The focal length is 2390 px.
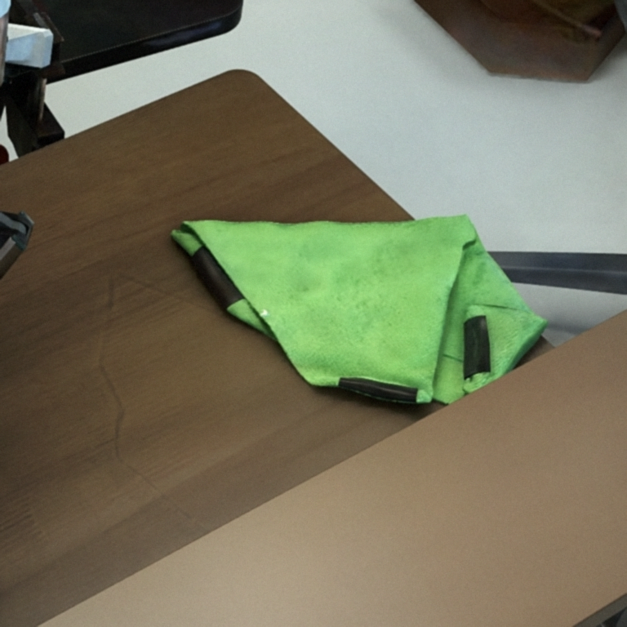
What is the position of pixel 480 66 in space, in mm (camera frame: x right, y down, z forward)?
(200, -296, 2873)

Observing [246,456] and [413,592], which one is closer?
[413,592]

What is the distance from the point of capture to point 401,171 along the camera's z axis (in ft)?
8.922

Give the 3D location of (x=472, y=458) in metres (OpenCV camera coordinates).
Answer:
(0.085, 0.078, 1.287)

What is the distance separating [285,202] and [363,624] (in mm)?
458

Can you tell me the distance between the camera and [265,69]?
9.250 ft

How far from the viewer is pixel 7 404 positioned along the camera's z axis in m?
1.439

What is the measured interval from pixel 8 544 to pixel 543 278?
117.7 cm

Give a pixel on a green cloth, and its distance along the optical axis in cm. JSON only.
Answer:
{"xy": [353, 280], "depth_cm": 153.8}

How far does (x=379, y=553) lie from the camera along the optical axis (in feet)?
4.047

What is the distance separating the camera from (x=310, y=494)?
4.115 ft

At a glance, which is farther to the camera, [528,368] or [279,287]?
[279,287]

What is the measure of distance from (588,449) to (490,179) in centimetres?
144.5

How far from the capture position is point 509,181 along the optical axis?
2730 millimetres

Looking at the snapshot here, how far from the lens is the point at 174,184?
62.71 inches

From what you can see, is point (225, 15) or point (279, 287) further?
point (225, 15)

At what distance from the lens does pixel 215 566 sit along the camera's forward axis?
3.979 ft

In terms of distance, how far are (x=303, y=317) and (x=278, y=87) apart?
1.317 m
